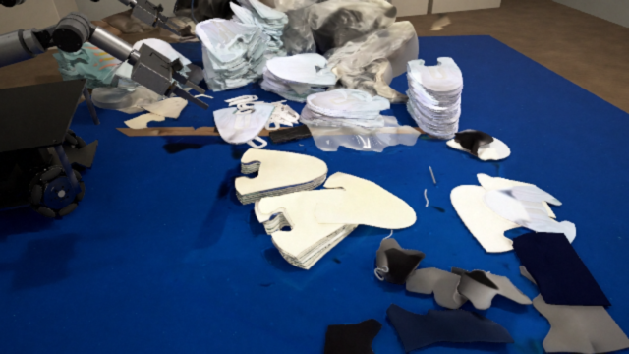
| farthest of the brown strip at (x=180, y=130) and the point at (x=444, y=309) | The brown strip at (x=180, y=130). |
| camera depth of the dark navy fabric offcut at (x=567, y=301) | 1076 mm. |
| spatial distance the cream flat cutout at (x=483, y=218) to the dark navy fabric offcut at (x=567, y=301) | 343 mm. |
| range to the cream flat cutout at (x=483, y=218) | 1345 mm. |
